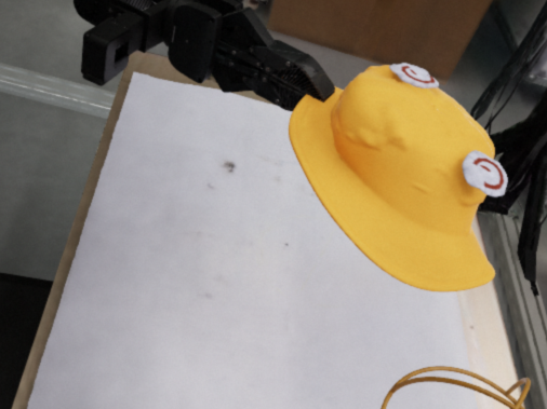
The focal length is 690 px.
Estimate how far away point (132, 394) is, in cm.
72.4
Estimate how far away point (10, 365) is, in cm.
111.2
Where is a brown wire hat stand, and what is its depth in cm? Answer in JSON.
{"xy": [516, 408], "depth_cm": 52.6}
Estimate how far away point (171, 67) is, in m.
1.179
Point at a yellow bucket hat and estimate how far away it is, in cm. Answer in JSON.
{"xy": [418, 167], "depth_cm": 54.4}
